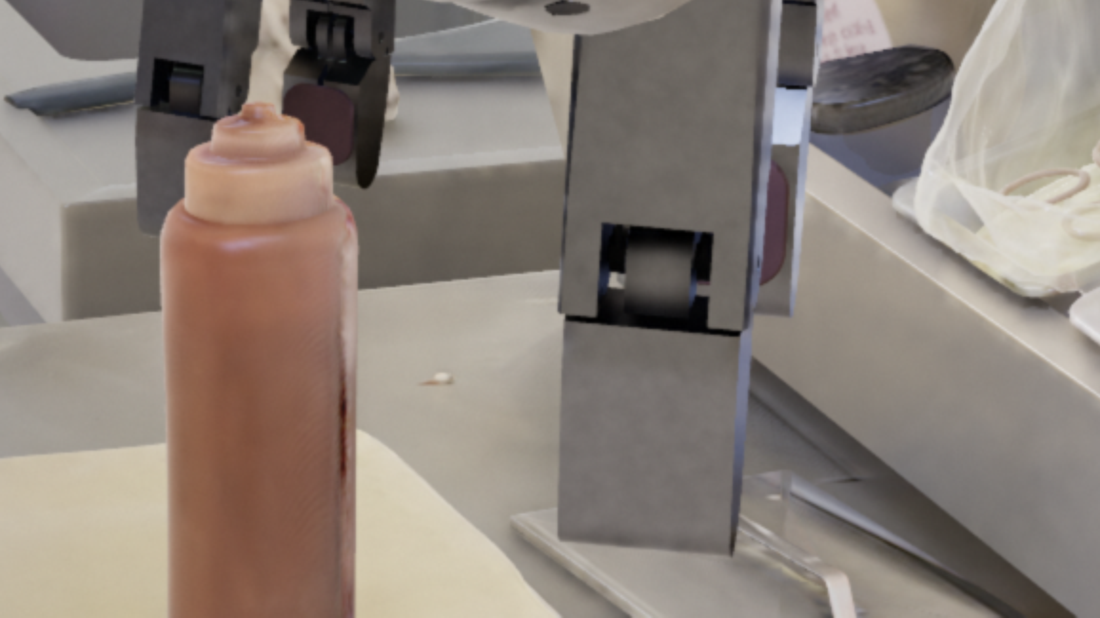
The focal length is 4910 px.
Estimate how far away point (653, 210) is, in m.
0.90
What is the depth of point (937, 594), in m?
2.01
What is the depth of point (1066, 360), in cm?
183.4
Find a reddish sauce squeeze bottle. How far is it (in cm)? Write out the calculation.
Location: (261, 388)
Endpoints: (166, 405), (355, 405)
Size in pixels = 355 - 166 = 189 px
Actual size ~ 6.8 cm
Distance from the camera = focal length * actual size / size in pixels = 4910 * 6.8 / 189 = 176.7 cm
